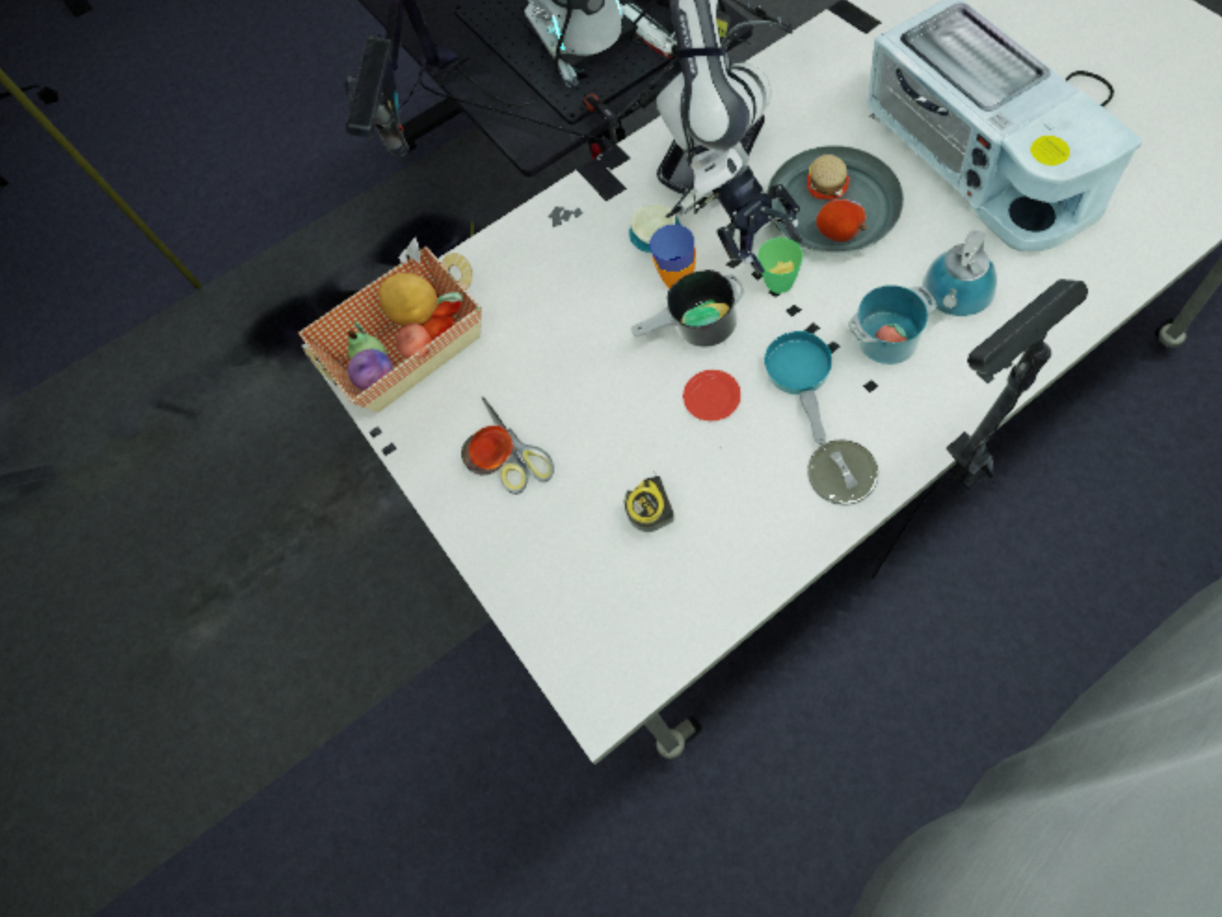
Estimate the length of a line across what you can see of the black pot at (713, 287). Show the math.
Real size ≈ 11.8 cm
Edges: (682, 338), (694, 271)
Size in pixels = √((694 - 682)² + (338 - 271)²) = 68 px
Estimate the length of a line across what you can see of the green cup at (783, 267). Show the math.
Real size ≈ 9.4 cm
Edges: (775, 238), (789, 289)
Size in pixels = √((789 - 775)² + (289 - 238)²) = 53 px
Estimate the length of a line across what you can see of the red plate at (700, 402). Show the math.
Real size ≈ 9.6 cm
Edges: (683, 396), (739, 396)
Size in pixels = 739 - 683 = 56 px
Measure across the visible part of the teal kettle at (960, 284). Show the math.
Real size ≈ 12.7 cm
Edges: (922, 277), (996, 291)
Size in pixels = √((996 - 922)² + (291 - 277)²) = 75 px
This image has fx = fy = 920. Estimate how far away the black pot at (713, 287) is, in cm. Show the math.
Depth = focal length · real size / size in pixels = 920 · 11.8 / 68 = 159.6 cm
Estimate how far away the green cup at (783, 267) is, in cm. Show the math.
Depth = focal length · real size / size in pixels = 920 · 9.4 / 53 = 163.2 cm
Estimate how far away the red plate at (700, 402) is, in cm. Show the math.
Depth = focal length · real size / size in pixels = 920 · 9.6 / 56 = 157.7 cm
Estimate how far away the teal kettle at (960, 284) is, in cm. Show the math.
Depth = focal length · real size / size in pixels = 920 · 12.7 / 75 = 155.8 cm
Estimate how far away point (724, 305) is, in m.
1.60
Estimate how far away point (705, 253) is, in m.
1.71
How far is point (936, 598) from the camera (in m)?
2.15
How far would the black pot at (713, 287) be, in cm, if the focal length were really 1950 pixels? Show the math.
Depth = focal length · real size / size in pixels = 1950 · 11.8 / 68 = 338.4 cm
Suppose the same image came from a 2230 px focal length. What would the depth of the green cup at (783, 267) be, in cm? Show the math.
Depth = focal length · real size / size in pixels = 2230 · 9.4 / 53 = 395.5 cm
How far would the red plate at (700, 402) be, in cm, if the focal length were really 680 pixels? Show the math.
Depth = focal length · real size / size in pixels = 680 · 9.6 / 56 = 116.6 cm
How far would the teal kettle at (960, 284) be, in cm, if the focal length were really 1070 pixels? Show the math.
Depth = focal length · real size / size in pixels = 1070 · 12.7 / 75 = 181.2 cm
